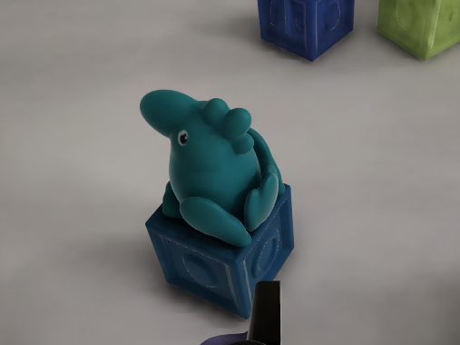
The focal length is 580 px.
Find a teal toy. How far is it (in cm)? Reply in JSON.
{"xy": [237, 192], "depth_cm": 26.2}
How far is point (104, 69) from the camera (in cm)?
45.3
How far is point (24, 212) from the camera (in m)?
0.363
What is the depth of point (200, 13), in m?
0.497
